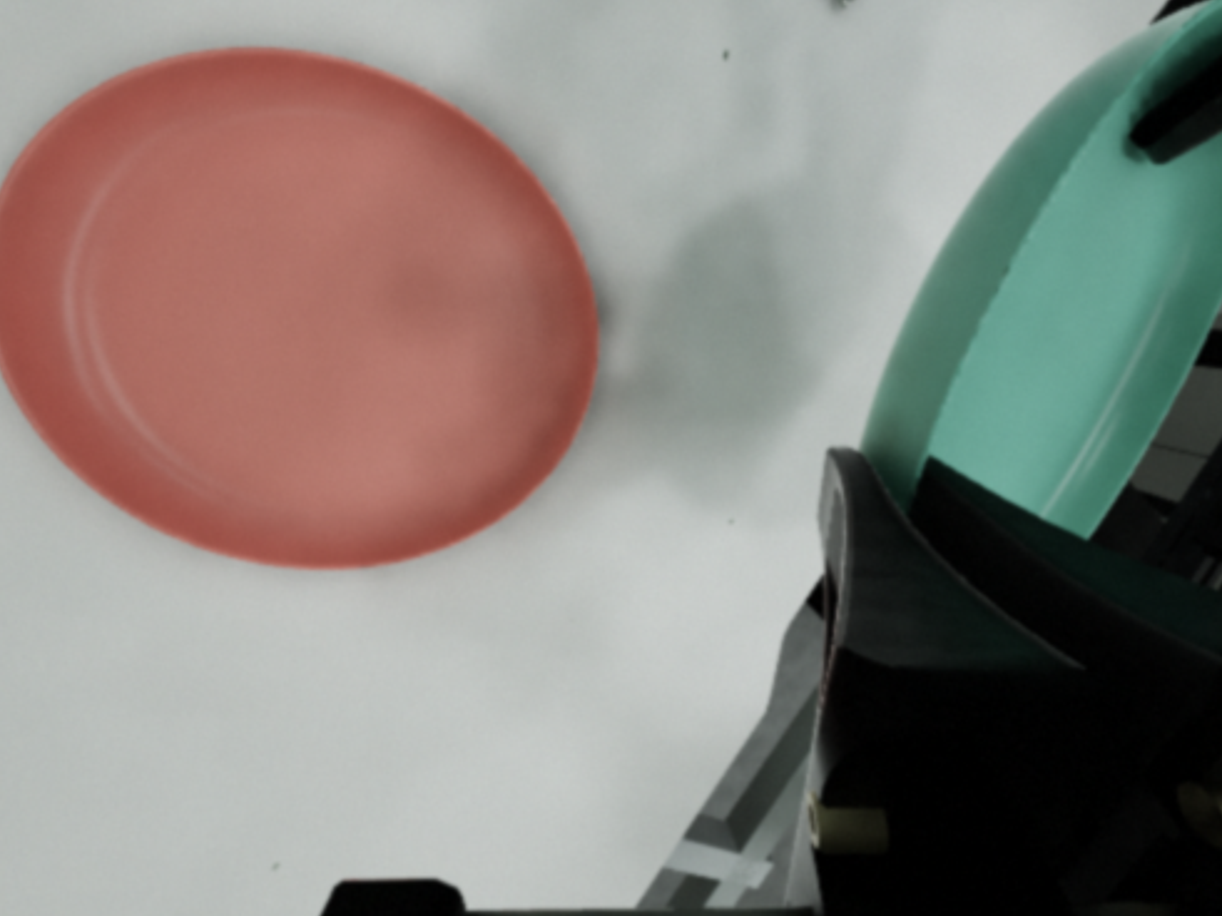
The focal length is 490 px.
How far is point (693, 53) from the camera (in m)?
0.235
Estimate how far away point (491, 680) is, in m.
0.267
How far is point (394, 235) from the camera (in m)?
0.206
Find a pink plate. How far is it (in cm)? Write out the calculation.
Position in the image: (150, 267)
Opposite edges: (209, 549), (370, 64)
Apparent size = √((370 - 209)² + (549 - 64)²) = 511 px
Physical size ≈ 19.8 cm
Distance from the camera = focal length × physical size / apparent size = 490 × 19.8 / 511 = 19.0 cm
